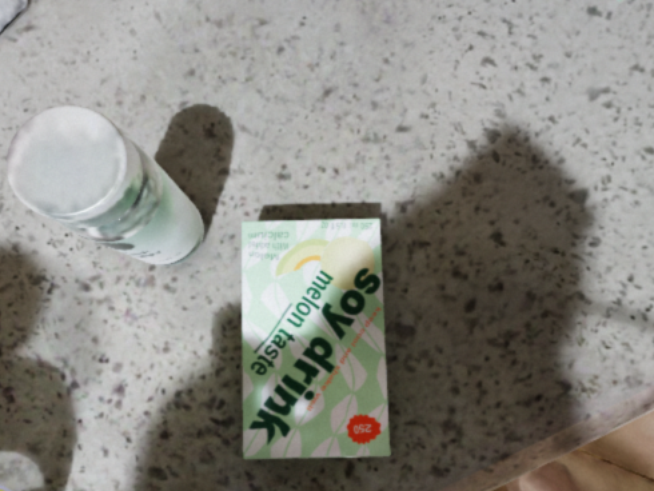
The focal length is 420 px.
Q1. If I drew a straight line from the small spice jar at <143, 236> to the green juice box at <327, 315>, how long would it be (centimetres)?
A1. The real-world distance between the small spice jar at <143, 236> and the green juice box at <327, 315> is approximately 8.6 cm.

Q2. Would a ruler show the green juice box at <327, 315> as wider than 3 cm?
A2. yes

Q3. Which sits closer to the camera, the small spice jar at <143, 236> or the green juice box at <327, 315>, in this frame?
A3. Between the small spice jar at <143, 236> and the green juice box at <327, 315>, the lens is nearest to the small spice jar.

